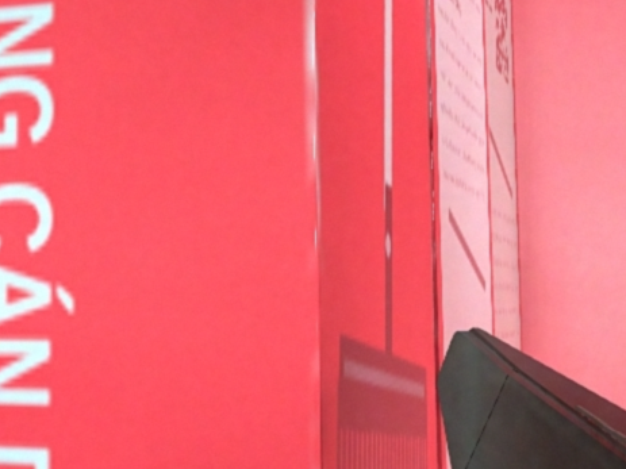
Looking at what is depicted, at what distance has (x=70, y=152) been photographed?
6.25 inches

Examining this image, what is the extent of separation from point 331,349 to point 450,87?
107 millimetres

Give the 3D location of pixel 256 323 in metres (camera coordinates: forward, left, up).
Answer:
(0.151, 0.007, -0.011)

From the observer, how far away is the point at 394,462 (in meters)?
0.188

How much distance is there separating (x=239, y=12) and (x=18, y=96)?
3.2 centimetres

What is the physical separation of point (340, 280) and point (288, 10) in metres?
0.034

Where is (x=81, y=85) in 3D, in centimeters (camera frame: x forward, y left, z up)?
(15.9, 2.9, 1.9)

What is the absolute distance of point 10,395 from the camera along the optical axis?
0.522ft

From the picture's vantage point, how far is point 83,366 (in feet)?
0.514

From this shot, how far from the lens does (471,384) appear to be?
5.71 inches

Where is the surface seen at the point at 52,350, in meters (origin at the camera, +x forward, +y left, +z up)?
(0.158, 0.033, -0.015)

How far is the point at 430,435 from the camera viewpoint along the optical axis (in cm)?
21.8

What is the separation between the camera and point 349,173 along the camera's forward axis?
16.6 cm

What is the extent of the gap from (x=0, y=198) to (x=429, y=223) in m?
0.087

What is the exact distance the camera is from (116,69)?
15.8 cm

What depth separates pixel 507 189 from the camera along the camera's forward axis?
35.4 centimetres

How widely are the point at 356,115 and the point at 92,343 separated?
47 millimetres
